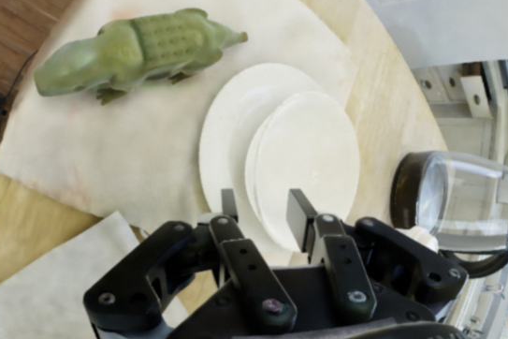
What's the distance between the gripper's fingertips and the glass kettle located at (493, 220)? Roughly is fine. The fingertips are 33cm from the glass kettle located at (493, 220).
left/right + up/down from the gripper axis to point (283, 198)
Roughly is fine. The in-plane displacement from the gripper axis to point (283, 198) amounts to 4cm right and 4cm down.
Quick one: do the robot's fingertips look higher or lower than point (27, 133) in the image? The robot's fingertips are lower in the image.
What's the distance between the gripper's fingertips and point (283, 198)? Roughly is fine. The fingertips are 11cm from point (283, 198).
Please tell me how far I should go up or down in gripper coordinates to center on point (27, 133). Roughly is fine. In the tool frame, the vertical correction needed to align with point (27, 133) is 4cm up.
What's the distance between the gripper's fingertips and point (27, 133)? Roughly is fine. The fingertips are 16cm from point (27, 133).
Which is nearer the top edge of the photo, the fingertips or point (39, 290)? The fingertips are closer to the top edge than point (39, 290).
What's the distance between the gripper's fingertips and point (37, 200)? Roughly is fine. The fingertips are 15cm from point (37, 200).
